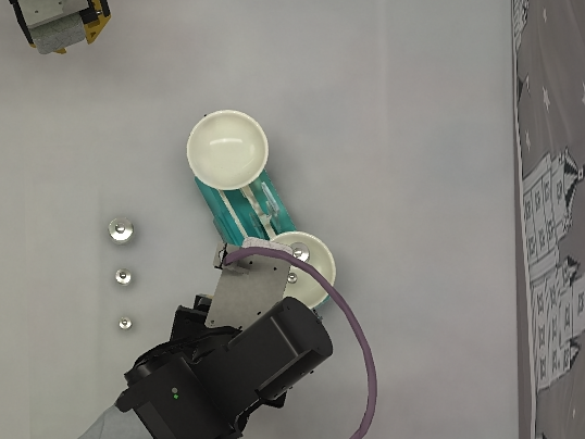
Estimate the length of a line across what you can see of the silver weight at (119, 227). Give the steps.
Real span ≈ 2.7 cm
Opposite edges: (115, 218), (128, 244)
Apparent span = sqrt((128 - 115)^2 + (244 - 218)^2) = 29 px
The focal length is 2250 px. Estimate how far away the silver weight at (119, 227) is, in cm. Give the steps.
Distance = focal length * real span / apparent span = 2250 * 2.7 / 29 = 209.5 cm
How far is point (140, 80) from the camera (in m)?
2.075
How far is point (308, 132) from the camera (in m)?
2.060
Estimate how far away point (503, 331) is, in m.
2.019
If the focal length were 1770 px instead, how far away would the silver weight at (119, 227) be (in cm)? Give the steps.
Distance = focal length * real span / apparent span = 1770 * 2.7 / 29 = 164.8 cm
